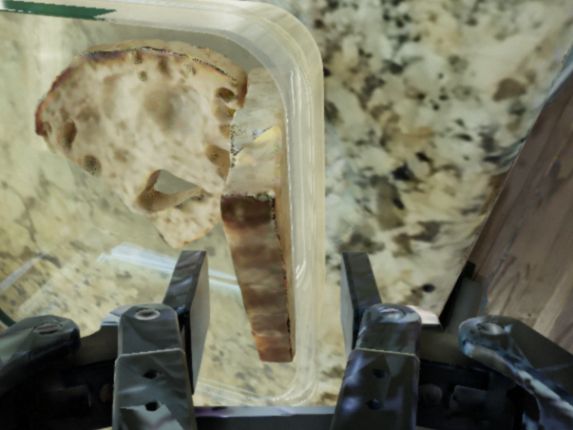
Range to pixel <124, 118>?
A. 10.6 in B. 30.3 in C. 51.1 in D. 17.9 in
A.
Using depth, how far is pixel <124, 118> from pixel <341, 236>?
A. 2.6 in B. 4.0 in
B.
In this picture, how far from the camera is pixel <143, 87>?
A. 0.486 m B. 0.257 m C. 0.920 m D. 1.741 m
B.
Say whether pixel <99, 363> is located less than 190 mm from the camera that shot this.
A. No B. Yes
B.
